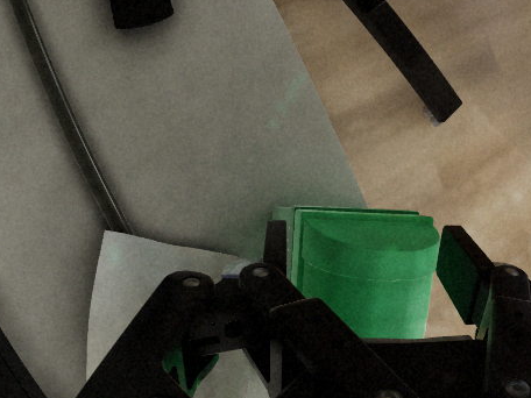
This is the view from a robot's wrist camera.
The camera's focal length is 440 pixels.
gripper tip distance to pixel column 246, row 232 = 5.4 in
Tool tip up/down in camera frame to pixel column 287, row 116 = up
pixel column 287, row 116 lateral displacement from the jaws = left 1.2 in
pixel column 287, row 116 axial distance ahead of gripper = 5.6 in
